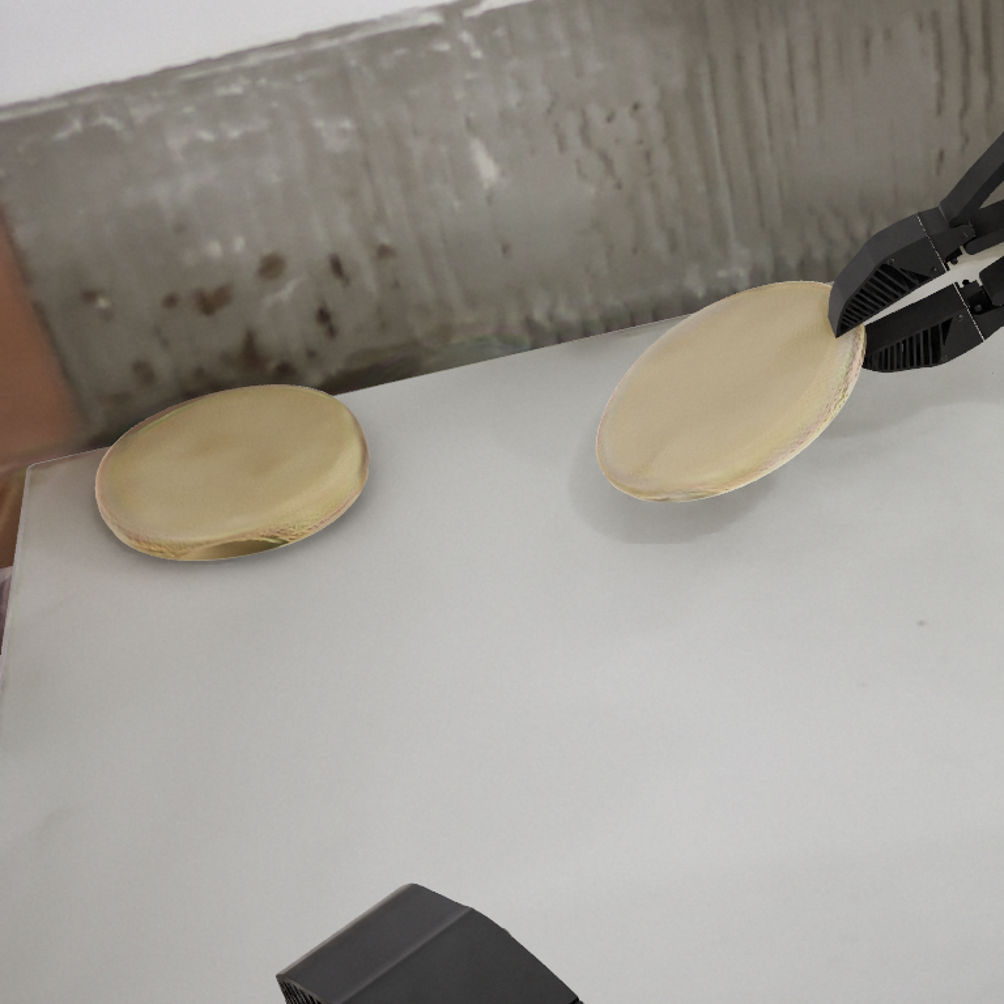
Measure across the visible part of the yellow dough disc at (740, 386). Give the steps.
True span ≈ 13.2 cm
Edges: (605, 477), (831, 326)
Span in pixels = √((831 - 605)² + (477 - 326)²) = 272 px
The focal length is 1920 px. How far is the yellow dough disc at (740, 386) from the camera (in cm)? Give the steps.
Depth = focal length × true span / span in pixels = 1920 × 13.2 / 272 = 93.2 cm
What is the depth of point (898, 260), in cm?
90.4
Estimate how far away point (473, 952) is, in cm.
30.5
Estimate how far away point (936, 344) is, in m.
0.943
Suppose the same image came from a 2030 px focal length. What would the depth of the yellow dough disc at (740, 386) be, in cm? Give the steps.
Depth = focal length × true span / span in pixels = 2030 × 13.2 / 272 = 98.5 cm
